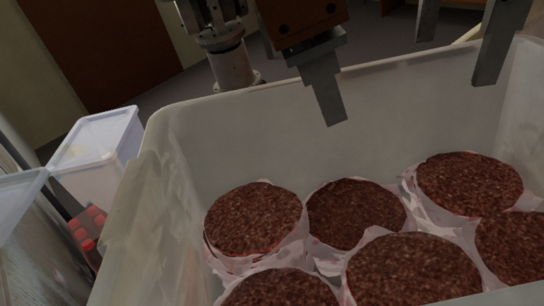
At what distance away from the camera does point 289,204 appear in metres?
0.440

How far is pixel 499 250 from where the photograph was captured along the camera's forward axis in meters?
0.354

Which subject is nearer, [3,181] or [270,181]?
[270,181]

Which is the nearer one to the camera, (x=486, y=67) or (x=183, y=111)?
(x=486, y=67)

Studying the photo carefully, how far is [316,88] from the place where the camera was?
24.9 centimetres

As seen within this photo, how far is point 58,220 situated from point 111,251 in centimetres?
179.3

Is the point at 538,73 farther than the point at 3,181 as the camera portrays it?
No

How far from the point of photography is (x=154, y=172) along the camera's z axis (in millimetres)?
356

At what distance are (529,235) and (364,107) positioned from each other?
0.724ft

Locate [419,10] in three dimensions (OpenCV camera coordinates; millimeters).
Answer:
(131, -126, 328)

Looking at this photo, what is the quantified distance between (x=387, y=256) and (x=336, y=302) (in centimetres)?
7.1

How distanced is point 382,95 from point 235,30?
0.516m

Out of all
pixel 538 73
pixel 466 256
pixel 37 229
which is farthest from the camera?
pixel 37 229

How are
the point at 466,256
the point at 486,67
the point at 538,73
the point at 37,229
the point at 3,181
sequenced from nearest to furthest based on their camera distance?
the point at 486,67, the point at 466,256, the point at 538,73, the point at 3,181, the point at 37,229

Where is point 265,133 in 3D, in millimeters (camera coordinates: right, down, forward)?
(-8, -25, 472)

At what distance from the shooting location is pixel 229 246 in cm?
40.6

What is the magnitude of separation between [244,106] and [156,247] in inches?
8.09

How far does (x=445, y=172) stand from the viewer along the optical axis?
46.8 centimetres

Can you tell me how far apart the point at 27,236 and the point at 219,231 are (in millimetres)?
999

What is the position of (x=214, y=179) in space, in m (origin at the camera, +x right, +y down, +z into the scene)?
(-0.077, 0.036, 0.496)

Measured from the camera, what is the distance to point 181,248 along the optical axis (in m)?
0.371

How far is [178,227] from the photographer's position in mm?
377

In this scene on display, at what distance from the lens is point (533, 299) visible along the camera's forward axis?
0.185 m
